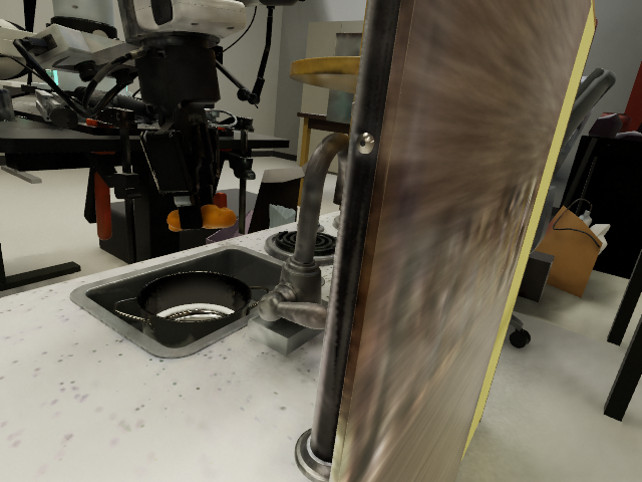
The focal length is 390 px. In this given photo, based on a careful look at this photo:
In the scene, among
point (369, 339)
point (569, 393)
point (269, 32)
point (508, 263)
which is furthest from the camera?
point (569, 393)

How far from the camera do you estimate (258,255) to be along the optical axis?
23.07 inches

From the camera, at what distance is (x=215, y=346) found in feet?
1.189

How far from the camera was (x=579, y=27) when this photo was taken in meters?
0.544

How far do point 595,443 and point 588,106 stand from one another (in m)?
1.011

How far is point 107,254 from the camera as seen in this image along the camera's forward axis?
6.359 feet

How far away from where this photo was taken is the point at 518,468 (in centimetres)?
97.7

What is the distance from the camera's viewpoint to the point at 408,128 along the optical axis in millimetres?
169

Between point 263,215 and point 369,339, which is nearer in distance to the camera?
point 369,339

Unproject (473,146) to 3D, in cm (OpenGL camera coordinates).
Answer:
(10.2, 6.3, -26.3)

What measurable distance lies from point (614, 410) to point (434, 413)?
1.130 m

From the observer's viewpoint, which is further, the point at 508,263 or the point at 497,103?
the point at 508,263

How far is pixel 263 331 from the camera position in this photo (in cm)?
37.2

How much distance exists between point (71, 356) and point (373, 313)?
0.275 meters

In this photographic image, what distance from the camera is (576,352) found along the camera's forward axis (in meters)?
1.536

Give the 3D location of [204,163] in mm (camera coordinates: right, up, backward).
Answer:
(-128, 85, -432)

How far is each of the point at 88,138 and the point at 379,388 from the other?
57.2 cm
